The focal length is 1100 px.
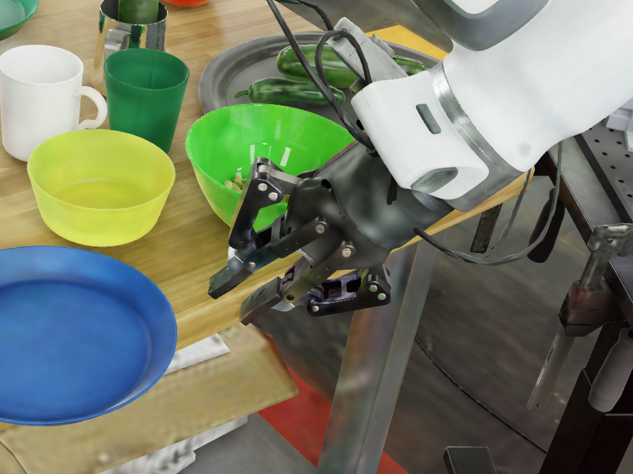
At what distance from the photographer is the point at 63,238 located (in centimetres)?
90.8

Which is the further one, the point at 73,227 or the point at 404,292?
the point at 404,292

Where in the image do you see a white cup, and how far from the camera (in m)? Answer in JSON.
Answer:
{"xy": [52, 111], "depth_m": 0.954}

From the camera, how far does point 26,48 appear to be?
0.983m

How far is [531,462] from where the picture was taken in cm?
185.1

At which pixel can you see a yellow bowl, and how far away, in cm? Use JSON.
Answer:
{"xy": [80, 170], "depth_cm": 96.2}

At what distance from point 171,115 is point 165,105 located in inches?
0.66

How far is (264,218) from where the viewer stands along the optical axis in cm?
89.3

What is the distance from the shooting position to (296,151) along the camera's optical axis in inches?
39.66

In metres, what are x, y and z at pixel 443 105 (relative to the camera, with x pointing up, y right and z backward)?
(0.079, 0.076, -0.656)

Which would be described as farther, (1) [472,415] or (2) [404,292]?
(1) [472,415]

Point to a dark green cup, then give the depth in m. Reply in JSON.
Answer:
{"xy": [134, 102], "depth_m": 0.967}

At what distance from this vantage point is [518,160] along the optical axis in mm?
661

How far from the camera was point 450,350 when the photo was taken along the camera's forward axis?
2.051 metres

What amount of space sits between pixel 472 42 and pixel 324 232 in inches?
6.40

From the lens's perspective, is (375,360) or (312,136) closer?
(312,136)

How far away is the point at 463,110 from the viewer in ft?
2.134

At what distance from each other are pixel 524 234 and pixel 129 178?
1564mm

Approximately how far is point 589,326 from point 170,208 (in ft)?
1.319

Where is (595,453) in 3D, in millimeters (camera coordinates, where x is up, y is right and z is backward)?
(-252, 324, -1278)
